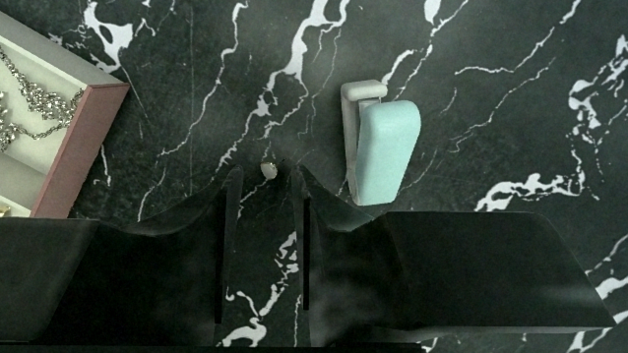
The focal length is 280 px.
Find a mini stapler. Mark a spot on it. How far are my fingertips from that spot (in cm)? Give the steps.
Where the fingertips would meet: at (267, 161), depth ≈ 14.2 cm
Mini stapler: at (376, 166), depth ≈ 12.3 cm
Forward = object depth − fingertip depth = 12.3 − 14.2 = -1.9 cm
Right of the fingertips ≈ 4.9 cm
Down from the fingertips ≈ 0.1 cm
Straight-line distance = √(forward² + right² + down²) = √((-1.9)² + 4.9² + 0.1²) = 5.3 cm
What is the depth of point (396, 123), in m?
0.107
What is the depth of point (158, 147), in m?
0.165
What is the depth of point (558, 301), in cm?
2.8
